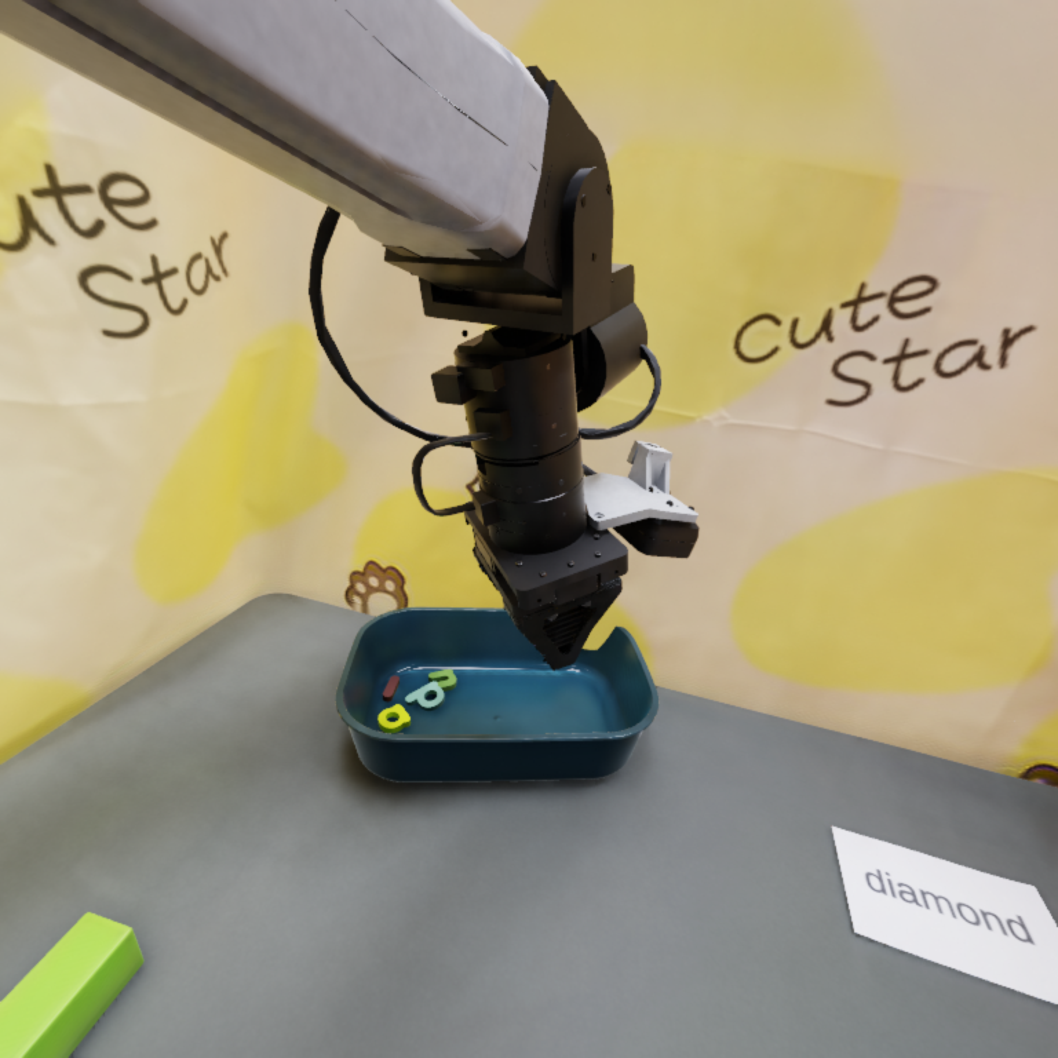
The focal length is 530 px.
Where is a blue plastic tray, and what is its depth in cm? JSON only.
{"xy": [595, 737], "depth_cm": 38.3}
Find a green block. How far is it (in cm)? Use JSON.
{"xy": [81, 992], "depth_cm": 25.5}
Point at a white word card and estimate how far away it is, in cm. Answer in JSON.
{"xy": [933, 915], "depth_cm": 34.8}
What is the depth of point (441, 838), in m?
0.371
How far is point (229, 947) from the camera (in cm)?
30.2
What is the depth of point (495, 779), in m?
0.406
